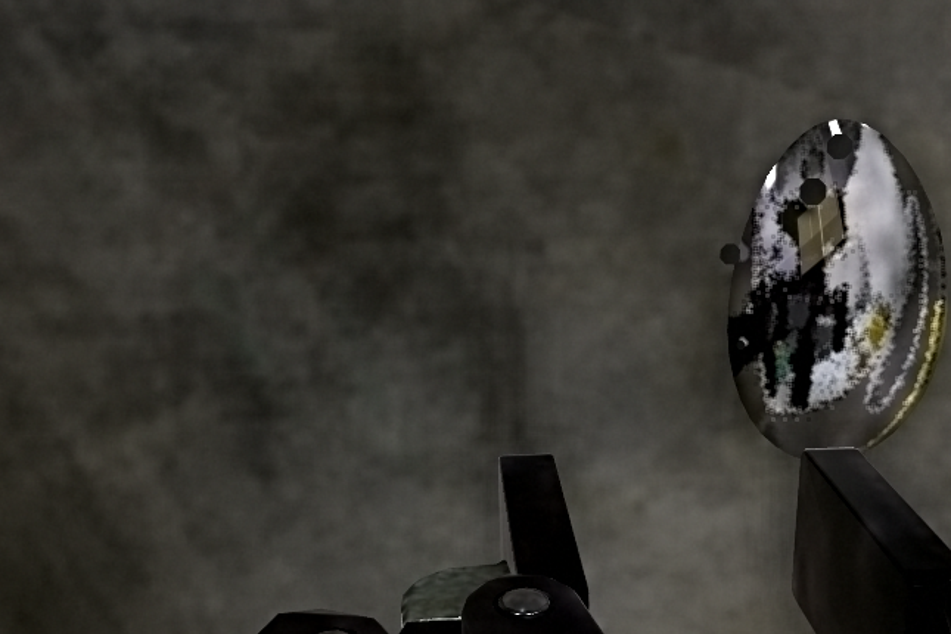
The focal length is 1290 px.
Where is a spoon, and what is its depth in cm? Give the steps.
Pixel: (873, 288)
Edges: (729, 296), (946, 277)
Span in the image = √((946 − 729)² + (296 − 277)²) = 218 px
True span ≈ 3.0 cm
Distance from the camera = focal length × true span ÷ span in the image = 1290 × 3.0 ÷ 218 = 17.8 cm
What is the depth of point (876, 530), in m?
0.140
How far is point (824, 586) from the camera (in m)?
0.156
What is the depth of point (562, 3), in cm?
16.8
